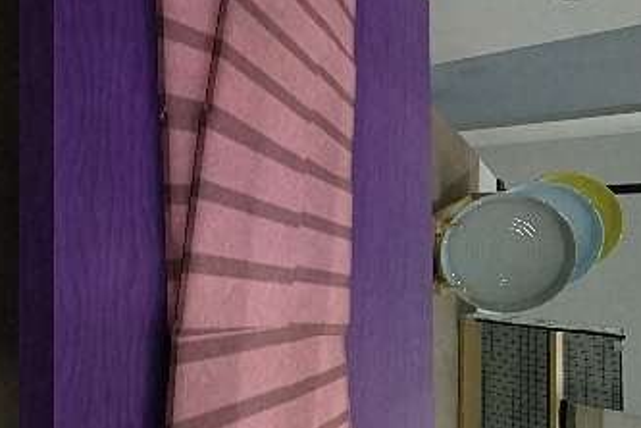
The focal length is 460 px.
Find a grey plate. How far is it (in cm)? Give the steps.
Pixel: (520, 232)
Opposite edges: (508, 192), (508, 314)
Span in the image = 314 - 192 = 122 px
True span: about 18.4 cm
Distance from the camera = focal length * true span / span in the image = 460 * 18.4 / 122 = 69.4 cm
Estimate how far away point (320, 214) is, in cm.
23.4
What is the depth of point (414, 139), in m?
0.39
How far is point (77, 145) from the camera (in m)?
0.14
